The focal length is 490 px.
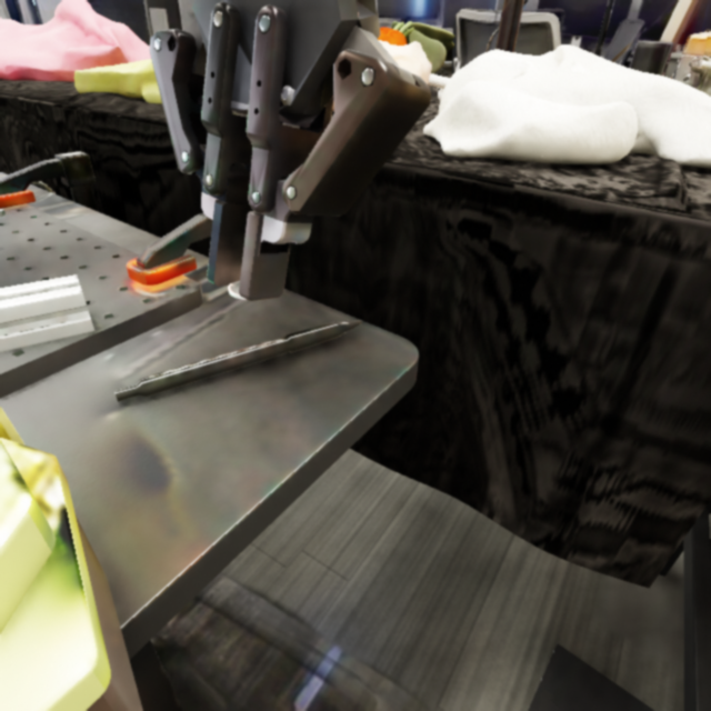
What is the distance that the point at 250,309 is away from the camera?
32.7cm

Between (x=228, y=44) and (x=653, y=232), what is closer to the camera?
(x=228, y=44)

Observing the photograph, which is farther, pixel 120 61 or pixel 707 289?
pixel 120 61

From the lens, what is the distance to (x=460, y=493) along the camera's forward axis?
472 mm

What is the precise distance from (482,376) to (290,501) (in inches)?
8.95

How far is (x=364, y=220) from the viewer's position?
38.4cm

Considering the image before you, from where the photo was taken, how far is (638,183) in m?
0.318

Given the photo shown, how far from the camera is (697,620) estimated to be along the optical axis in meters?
0.754

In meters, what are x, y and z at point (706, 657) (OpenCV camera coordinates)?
(0.512, 0.441, 0.710)

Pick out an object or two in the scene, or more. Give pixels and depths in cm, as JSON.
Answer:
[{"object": "white cloth", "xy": [548, 110], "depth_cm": 34.9}, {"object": "pen", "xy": [127, 392], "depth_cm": 24.3}]

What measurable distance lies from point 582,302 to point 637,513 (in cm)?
17.7

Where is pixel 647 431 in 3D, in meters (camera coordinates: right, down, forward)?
(0.205, 0.054, 0.342)

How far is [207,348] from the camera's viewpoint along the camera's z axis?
28.9 cm

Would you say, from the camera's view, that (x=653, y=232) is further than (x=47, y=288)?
Yes

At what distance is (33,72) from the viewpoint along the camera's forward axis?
0.623m

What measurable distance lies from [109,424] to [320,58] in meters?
0.186

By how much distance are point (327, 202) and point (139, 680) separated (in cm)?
70.7

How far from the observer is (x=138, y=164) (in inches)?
19.00
